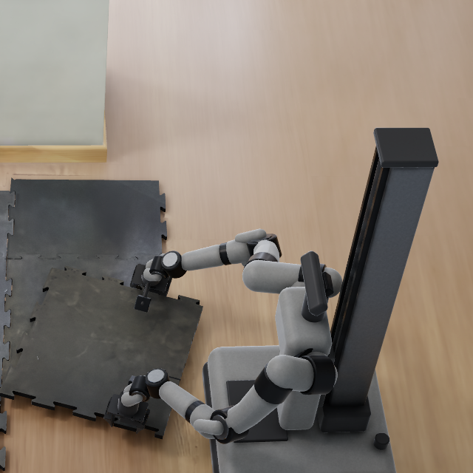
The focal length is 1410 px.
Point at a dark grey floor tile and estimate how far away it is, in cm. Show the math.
Position in the image: (59, 215)
Endpoints: (8, 218), (160, 218)
Apparent size = 160 - 8 = 152 px
Real size ≈ 47.8 cm
Distance = focal length · real size / apparent size = 1410 · 47.8 / 152 = 443.4 cm
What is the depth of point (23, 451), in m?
3.90
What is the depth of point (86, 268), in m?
4.33
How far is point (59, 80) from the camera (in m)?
4.39
